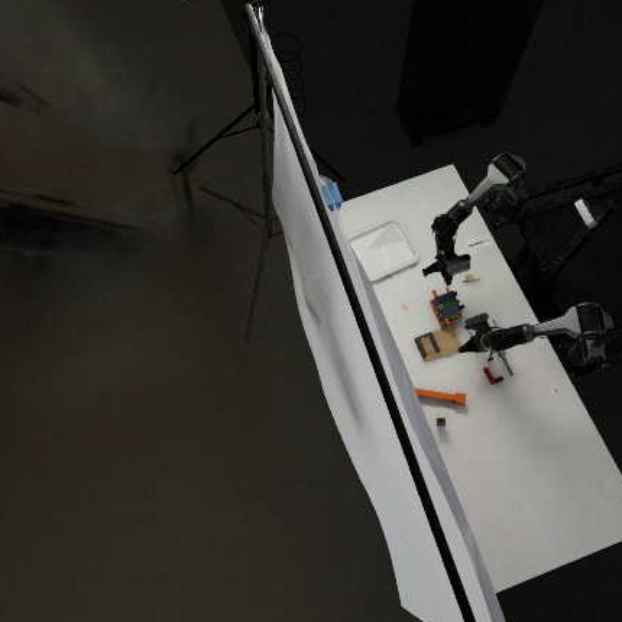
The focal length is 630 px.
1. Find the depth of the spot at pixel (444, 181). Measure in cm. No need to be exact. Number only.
241
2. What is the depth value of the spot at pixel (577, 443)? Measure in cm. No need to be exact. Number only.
207
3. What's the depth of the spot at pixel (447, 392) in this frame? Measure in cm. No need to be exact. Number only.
214
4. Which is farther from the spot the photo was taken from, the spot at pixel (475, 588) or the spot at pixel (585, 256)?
spot at pixel (585, 256)
